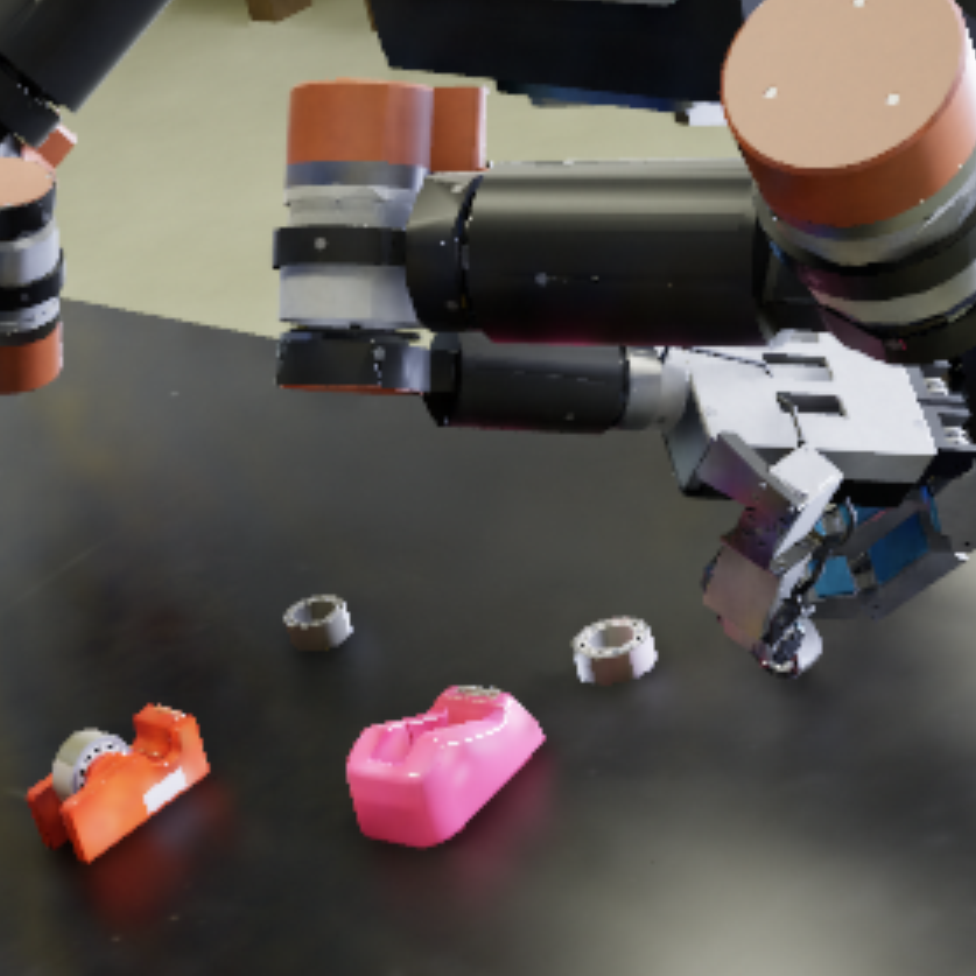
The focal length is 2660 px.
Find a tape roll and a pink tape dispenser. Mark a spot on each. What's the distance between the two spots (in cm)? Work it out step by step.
Tape roll: pixel (599, 652), depth ~ 137.8 cm
Pink tape dispenser: pixel (386, 767), depth ~ 128.7 cm
Difference across the image ~ 12.9 cm
Depth difference = 137.8 - 128.7 = 9.1 cm
Total distance = sqrt(difference across the image**2 + depth difference**2) = sqrt(12.9**2 + 9.1**2) = 15.8 cm
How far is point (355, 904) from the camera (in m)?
1.271
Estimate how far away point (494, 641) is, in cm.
145.1
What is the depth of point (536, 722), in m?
1.368
